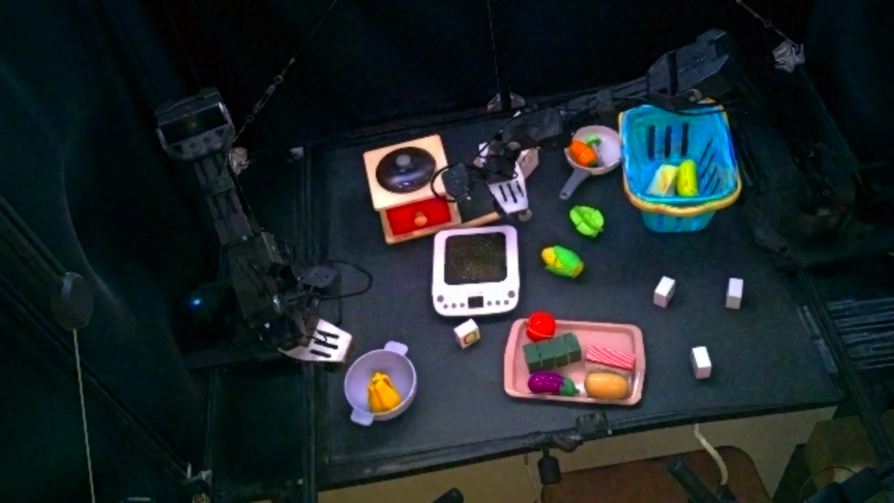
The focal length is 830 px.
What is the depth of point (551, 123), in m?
1.313
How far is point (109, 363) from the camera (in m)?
1.089
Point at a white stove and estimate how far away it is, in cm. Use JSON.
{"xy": [489, 256], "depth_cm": 149.9}
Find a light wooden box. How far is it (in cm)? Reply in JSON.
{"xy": [408, 214], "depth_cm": 154.8}
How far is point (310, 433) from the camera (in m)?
1.353
